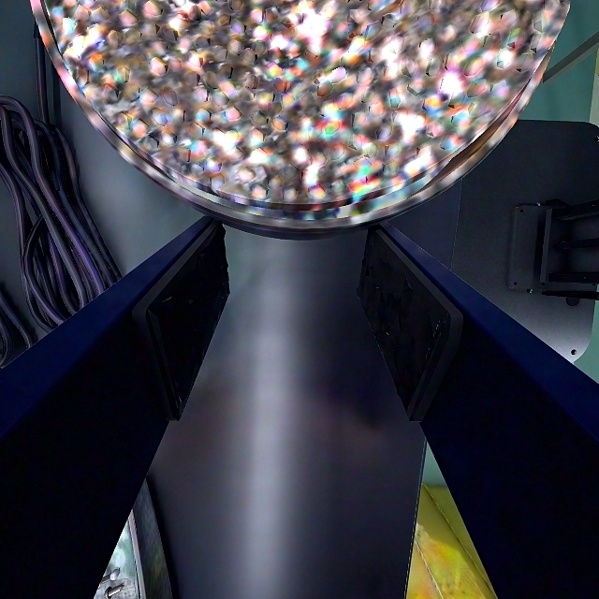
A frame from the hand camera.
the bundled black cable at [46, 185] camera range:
13.1 cm
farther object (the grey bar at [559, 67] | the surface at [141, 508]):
the grey bar at [559, 67]
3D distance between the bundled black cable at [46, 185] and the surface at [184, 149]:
11.5 cm
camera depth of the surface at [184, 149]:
6.6 cm
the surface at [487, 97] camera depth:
6.3 cm
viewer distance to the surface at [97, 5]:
6.6 cm
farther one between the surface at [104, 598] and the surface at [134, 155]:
the surface at [104, 598]
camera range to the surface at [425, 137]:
6.6 cm
